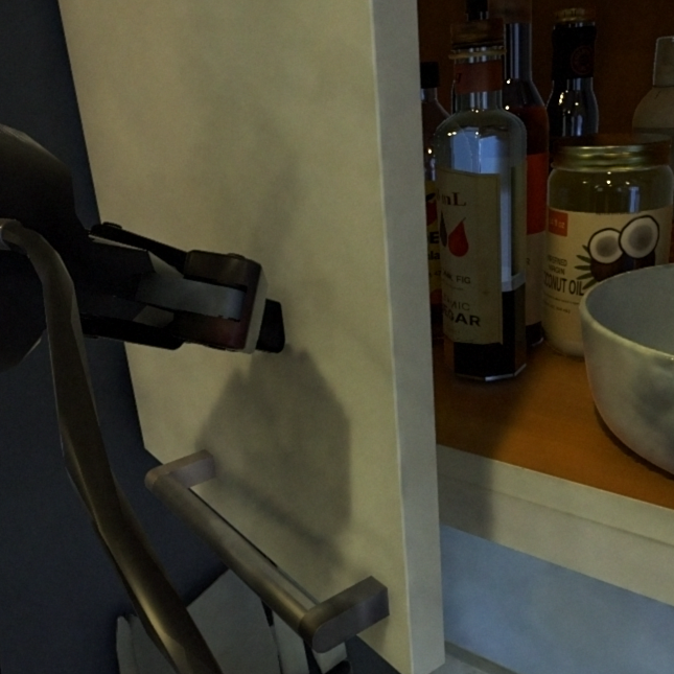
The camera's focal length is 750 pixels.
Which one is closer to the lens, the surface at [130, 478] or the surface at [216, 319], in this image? The surface at [216, 319]
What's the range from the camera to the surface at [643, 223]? 0.446 m
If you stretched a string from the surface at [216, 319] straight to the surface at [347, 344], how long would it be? 0.076 m
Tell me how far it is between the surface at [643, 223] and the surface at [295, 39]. 0.272 m
